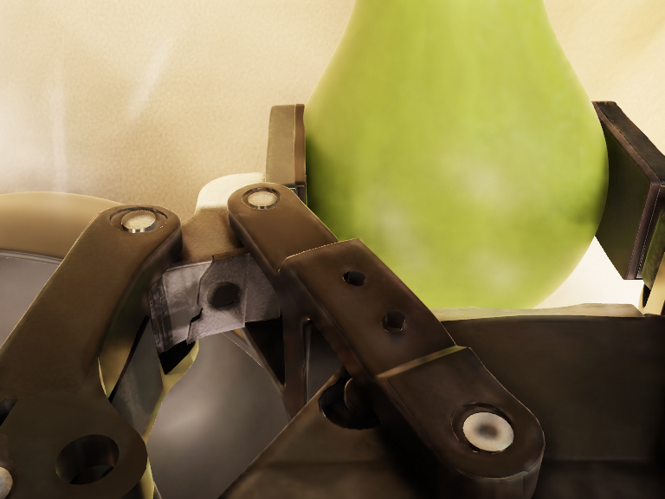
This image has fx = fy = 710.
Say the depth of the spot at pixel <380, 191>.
12.3 centimeters
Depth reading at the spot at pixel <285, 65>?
20.9 centimeters
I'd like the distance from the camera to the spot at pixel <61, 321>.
8.7 centimeters
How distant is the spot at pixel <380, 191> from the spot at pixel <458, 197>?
1.3 centimeters
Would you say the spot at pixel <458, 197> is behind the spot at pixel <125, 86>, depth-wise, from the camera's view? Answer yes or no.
no
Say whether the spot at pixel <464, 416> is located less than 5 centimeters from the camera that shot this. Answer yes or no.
no
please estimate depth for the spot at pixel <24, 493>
6.8 centimeters
